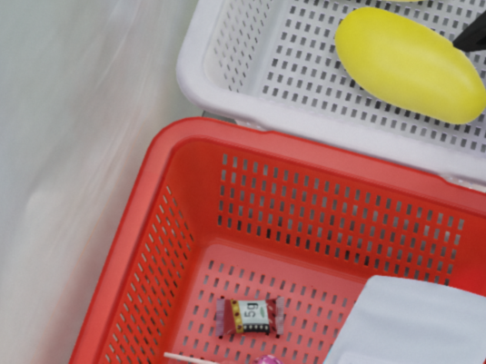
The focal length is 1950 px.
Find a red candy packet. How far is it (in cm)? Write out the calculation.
Pixel: (257, 310)
Opposite edges: (216, 317), (283, 316)
Size in the image = sqrt((283 - 216)^2 + (317 - 316)^2) = 67 px
Physical size: about 4.6 cm
Distance from the camera = focal length * physical size / size in the image = 1950 * 4.6 / 67 = 133.9 cm
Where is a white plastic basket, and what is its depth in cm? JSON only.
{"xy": [204, 78], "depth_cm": 132.7}
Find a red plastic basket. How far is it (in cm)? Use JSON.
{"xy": [476, 264], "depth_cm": 131.8}
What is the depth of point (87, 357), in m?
1.23
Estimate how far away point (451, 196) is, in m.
1.29
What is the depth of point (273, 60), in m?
1.46
